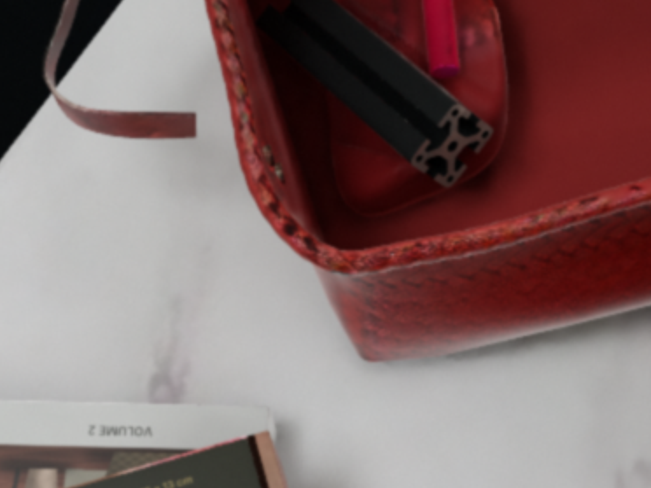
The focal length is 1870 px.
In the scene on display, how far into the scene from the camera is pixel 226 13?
91.7 cm

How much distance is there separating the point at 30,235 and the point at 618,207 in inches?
14.10

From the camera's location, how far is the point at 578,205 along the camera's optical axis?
863 millimetres

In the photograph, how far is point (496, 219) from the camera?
1033 millimetres

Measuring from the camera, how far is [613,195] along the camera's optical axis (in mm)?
864

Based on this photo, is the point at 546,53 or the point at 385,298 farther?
the point at 546,53

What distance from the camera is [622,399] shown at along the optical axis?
0.99 m

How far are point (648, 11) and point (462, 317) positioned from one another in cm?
25.1

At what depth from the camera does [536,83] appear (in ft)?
3.48

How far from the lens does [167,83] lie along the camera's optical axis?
1086 millimetres

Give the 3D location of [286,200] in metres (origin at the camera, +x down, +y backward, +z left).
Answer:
(-0.021, -0.919, 0.019)

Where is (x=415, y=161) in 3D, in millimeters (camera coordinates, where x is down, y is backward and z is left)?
(-42, -954, -46)

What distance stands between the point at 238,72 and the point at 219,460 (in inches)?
7.34

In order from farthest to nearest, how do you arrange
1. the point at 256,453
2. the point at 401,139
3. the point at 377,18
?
the point at 377,18, the point at 401,139, the point at 256,453

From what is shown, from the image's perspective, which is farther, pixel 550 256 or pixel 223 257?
pixel 223 257

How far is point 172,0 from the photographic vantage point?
110.6 centimetres

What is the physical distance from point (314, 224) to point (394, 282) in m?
0.14

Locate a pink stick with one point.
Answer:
(440, 6)
